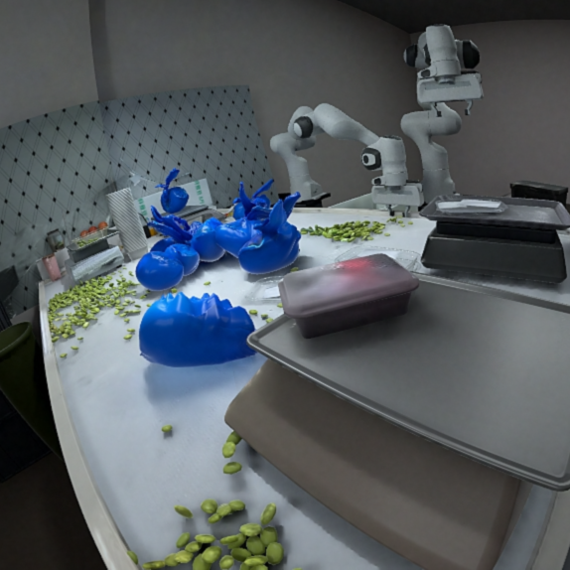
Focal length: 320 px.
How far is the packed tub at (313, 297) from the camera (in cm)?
34.3
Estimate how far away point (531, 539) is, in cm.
16.5
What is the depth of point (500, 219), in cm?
53.2
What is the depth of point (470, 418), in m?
0.20
